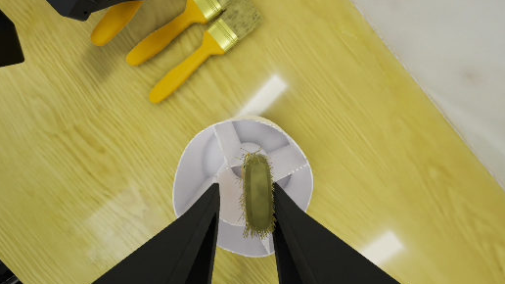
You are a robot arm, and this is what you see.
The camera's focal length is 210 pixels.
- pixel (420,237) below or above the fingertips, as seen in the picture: Below.
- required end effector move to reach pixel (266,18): Right: 2.9 cm; up: 9.3 cm; forward: 21.2 cm.
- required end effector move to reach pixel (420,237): Right: 23.6 cm; down: 17.9 cm; forward: 9.5 cm.
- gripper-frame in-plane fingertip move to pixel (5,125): Left: 33.1 cm; down: 4.1 cm.
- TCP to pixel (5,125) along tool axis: 18.6 cm.
